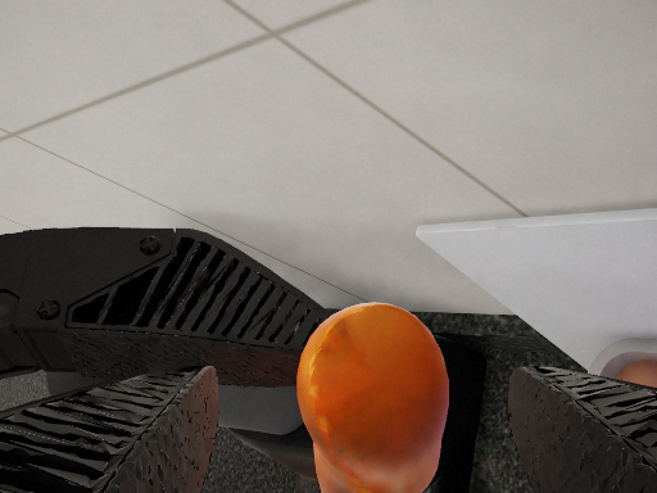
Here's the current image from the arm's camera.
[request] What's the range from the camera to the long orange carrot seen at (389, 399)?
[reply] 108 mm
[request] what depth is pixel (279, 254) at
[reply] 691 mm
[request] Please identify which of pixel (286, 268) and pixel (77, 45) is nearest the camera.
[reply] pixel (77, 45)
